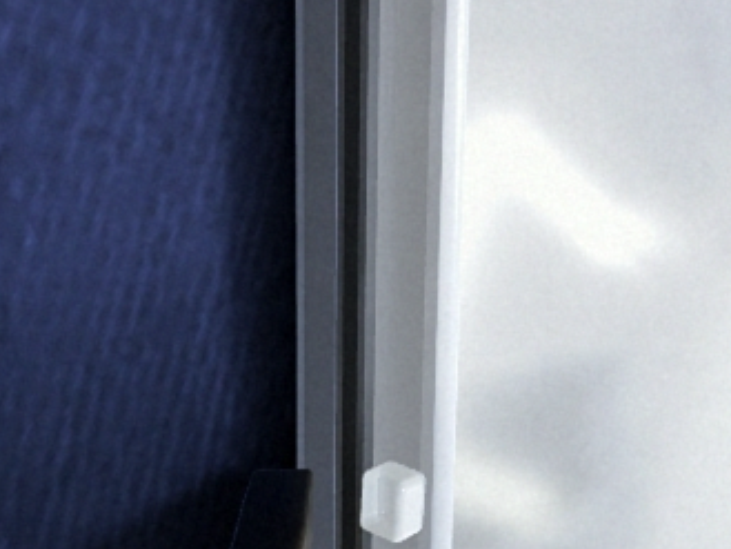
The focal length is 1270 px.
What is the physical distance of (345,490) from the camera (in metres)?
0.16

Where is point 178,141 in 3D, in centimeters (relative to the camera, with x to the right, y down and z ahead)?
(-2.0, -1.4, 14.0)

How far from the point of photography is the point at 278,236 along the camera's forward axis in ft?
0.50

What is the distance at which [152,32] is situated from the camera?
135mm

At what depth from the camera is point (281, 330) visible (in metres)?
0.16

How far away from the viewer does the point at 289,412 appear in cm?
16.0

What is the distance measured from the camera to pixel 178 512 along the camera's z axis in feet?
0.50

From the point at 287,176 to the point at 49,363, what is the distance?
35 mm

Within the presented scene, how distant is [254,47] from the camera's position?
0.474 ft

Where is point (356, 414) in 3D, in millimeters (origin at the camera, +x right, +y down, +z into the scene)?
(-1, 17, 154)

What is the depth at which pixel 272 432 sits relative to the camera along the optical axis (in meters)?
0.16

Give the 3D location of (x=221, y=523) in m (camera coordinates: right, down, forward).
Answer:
(-0.017, 0.030, 0.156)

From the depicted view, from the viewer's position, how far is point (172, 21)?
13.6 centimetres

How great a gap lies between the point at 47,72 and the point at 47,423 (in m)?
0.04

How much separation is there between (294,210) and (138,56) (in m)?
0.03
